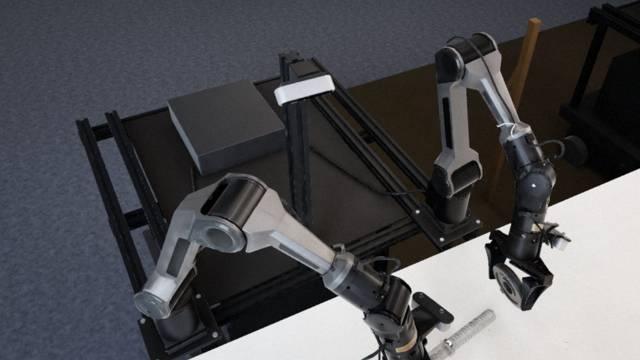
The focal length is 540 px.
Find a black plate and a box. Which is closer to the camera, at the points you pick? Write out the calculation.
Black plate: at (512, 281), depth ~ 98.4 cm
Box: at (225, 130), depth ~ 137.9 cm
Compare the depths: 98.4 < 137.9
Closer to the camera: black plate
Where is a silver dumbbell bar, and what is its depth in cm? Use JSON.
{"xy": [467, 334], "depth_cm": 96.5}
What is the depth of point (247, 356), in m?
0.99
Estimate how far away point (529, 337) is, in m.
1.06
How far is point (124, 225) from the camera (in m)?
1.19
